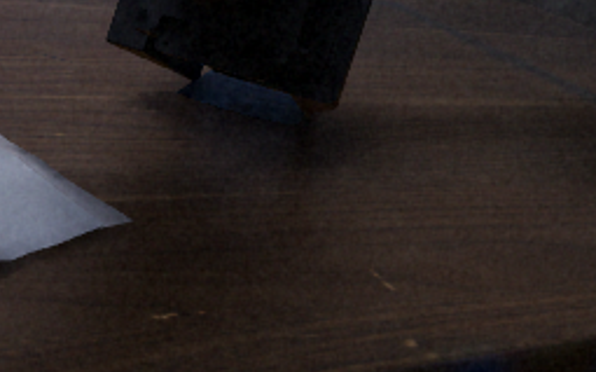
Question: how far away is point (491, 190) from the camera in this shot
Give it in millimetres. Reply in plain English.
Answer: The camera is 381 mm from point (491, 190).

Question: How far does the camera sit from point (470, 356), in millimetres? Reply in plain English.
Answer: 252 mm.

Question: Can you tell how far point (527, 52) is from the camera, in millimetres? Reply in plain English.
Answer: 684 mm, roughly.

Question: Based on this photo, what's the distance between point (527, 52) and point (491, 190), in millimetres? Reply in plain English.
Answer: I'd say 340 mm.

Question: Camera-to-point (225, 284) range, in millimetres? Reply in plain English.
Answer: Looks like 255 mm.

Question: Identify the one closer to the camera: point (484, 286) or point (80, 312). Reply in plain English.
Answer: Going with point (80, 312).

